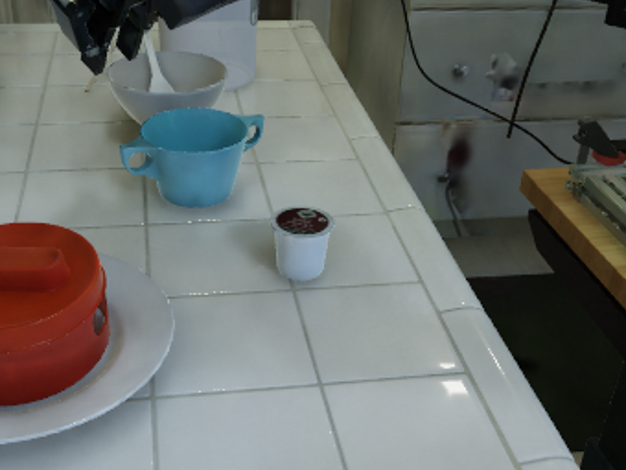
Question: Looking at the picture, what's the actual width of the small coffee pod in centimetres? No need to be exact.
Answer: About 4 cm, judging by the image.

Question: For a 20 cm opening, is the blue cup seen at column 197, row 141 narrow enough?
Answer: Yes.

Question: If you stretched a string from the small coffee pod seen at column 308, row 227 straight to the blue cup seen at column 197, row 141, how long would it be in centimetres? No need to be exact.
Answer: Straight line: 20 cm.

Question: I need the length of the small coffee pod. Answer in centimetres. No need to be exact.
Answer: That's around 6 cm.

Question: What's the distance from my viewpoint to the blue cup seen at column 197, row 141 in centimetres? No need to be exact.
Answer: It's 81 cm away.

